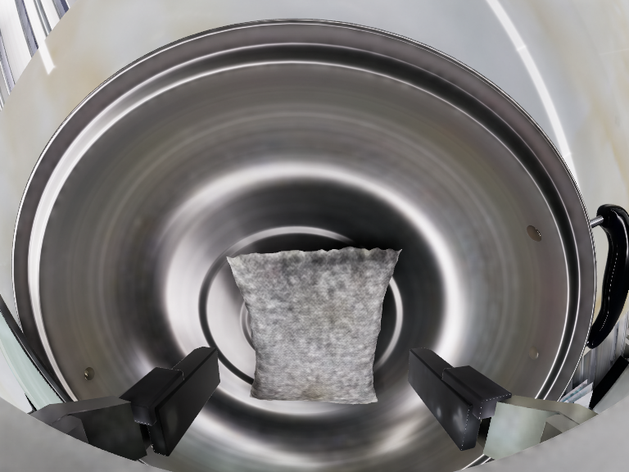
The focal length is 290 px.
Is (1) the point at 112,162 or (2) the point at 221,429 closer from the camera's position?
(1) the point at 112,162

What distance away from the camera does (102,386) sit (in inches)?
5.27

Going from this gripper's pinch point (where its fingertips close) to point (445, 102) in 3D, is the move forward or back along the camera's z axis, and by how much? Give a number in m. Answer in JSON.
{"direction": "back", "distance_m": 0.046}

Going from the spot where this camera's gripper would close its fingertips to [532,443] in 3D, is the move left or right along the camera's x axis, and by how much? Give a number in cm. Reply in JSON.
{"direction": "right", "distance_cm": 5.5}

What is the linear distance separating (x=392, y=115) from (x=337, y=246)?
8.1 cm

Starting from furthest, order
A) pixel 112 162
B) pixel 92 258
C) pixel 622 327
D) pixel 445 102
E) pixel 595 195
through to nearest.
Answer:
pixel 622 327 > pixel 595 195 > pixel 92 258 > pixel 112 162 > pixel 445 102

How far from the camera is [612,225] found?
76 millimetres

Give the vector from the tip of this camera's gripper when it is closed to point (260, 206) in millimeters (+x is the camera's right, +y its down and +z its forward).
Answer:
(-28, -73, 35)

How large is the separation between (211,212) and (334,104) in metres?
0.090

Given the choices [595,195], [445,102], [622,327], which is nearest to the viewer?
[445,102]

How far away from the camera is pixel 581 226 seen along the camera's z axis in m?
0.074

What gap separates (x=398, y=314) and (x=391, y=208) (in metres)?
0.067

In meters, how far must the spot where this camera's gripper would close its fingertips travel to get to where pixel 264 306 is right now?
0.047

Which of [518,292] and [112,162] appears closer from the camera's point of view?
[112,162]

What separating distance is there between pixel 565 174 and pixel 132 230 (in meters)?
0.192

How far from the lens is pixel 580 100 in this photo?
0.130 m

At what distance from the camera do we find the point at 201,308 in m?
0.172

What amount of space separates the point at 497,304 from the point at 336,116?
0.440 ft

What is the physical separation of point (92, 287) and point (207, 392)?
95mm

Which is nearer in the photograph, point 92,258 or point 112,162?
point 112,162

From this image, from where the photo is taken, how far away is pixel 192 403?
3.23 inches

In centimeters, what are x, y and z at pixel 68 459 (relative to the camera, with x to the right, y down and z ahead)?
(-3.5, 3.2, 2.2)

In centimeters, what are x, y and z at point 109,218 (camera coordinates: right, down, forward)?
(-10.2, -0.9, 12.1)

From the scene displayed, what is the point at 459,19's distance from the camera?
12.1 centimetres

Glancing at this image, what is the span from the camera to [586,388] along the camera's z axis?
199 mm

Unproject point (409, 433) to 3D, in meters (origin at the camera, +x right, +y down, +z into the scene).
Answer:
(0.070, 0.146, 0.176)

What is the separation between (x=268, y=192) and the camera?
150 millimetres
